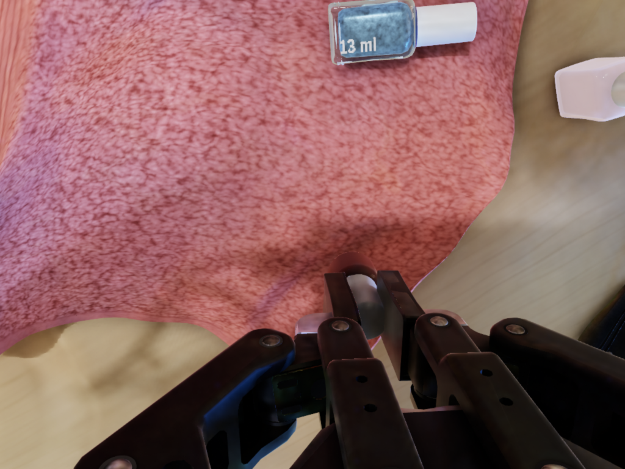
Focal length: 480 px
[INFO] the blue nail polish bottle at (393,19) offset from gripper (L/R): 1.0 inches to the right
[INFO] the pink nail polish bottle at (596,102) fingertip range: 6.6 inches
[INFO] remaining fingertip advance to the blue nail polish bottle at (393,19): 3.1 inches
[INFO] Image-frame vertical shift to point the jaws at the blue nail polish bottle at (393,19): up
